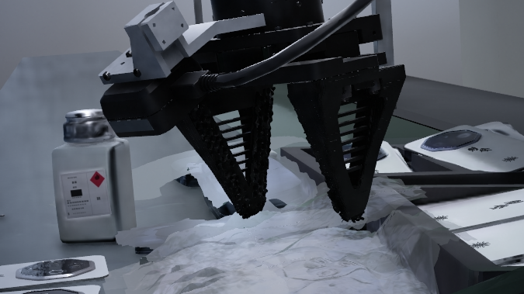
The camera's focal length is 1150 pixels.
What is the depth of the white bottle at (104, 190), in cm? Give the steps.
Real size ≈ 6.9 cm
Endpoints: (54, 195), (133, 188)
Apparent size = √((133 - 54)² + (195 - 188)²) = 79 px
Distance from the camera = focal length × real size / apparent size = 1150 × 6.9 / 79 = 100.4 cm
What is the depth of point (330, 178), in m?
0.571
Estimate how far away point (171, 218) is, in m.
1.028
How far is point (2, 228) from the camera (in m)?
1.034
